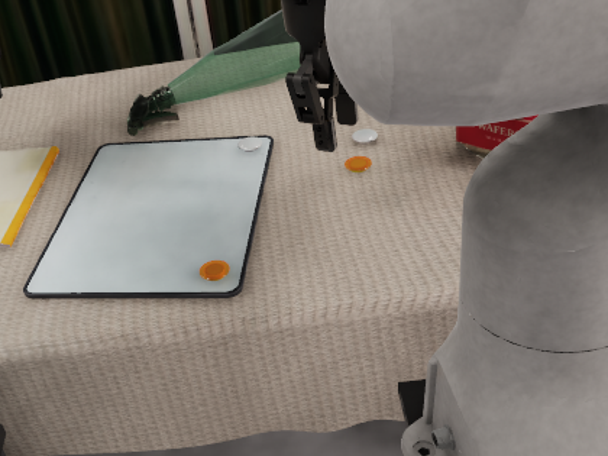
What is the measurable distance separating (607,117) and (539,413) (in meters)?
0.177

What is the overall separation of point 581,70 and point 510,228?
0.346 feet

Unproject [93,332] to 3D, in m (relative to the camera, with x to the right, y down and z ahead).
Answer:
(-0.201, 0.099, 0.757)

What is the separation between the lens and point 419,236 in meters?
0.835

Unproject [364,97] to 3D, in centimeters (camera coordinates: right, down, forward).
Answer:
(2.7, -6.2, 40.6)

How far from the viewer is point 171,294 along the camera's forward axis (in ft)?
2.569

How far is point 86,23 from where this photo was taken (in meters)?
1.383

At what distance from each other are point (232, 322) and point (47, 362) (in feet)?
0.594

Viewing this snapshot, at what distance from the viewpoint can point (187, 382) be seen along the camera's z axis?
77.8 centimetres

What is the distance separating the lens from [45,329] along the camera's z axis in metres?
0.766

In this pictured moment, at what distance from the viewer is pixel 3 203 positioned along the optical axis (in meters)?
0.945

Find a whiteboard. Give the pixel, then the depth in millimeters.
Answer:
(120, 248), 854 millimeters

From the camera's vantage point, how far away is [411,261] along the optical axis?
31.67 inches

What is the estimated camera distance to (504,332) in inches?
19.83
